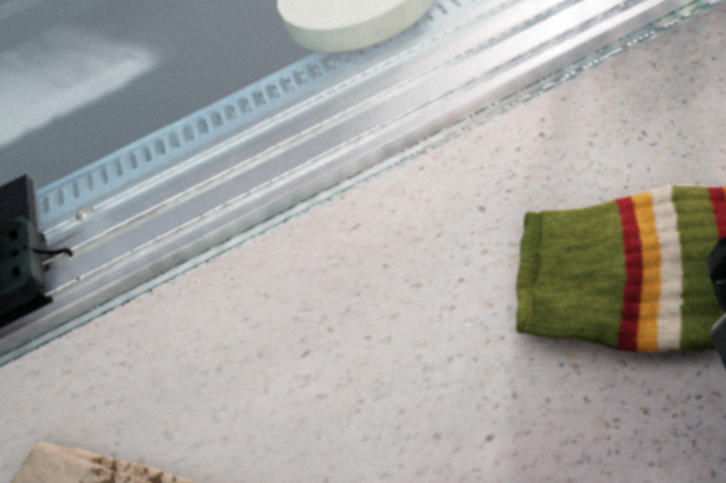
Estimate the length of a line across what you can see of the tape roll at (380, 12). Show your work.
Physical size ≈ 12.0 cm
Edges: (277, 0), (434, 0)
Apparent size = 434 - 277 = 157 px
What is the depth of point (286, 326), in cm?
39.2
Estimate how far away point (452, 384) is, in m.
0.35
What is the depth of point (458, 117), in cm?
46.7
